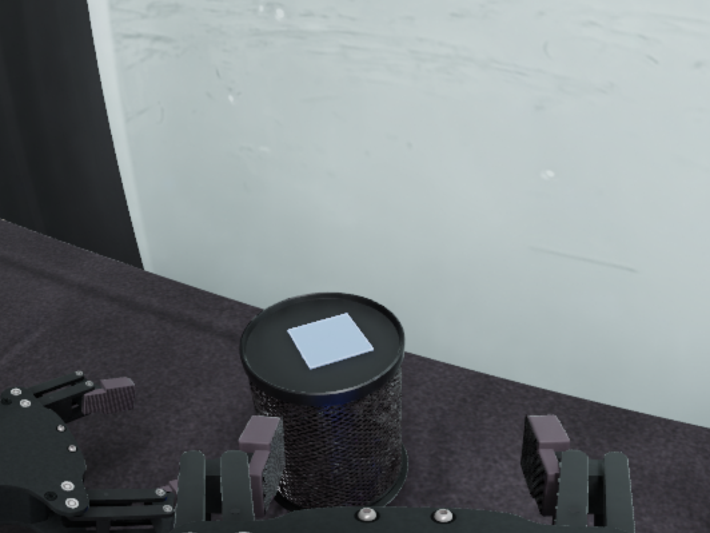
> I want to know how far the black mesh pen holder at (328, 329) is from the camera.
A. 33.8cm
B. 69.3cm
A.
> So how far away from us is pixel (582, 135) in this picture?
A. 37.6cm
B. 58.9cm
B.
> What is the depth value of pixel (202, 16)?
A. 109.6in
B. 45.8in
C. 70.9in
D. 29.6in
D.
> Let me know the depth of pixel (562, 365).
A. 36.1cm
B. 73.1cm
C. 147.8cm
B.
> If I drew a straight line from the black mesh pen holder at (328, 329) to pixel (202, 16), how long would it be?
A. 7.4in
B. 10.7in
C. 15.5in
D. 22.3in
D.
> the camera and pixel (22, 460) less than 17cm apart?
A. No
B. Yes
A.
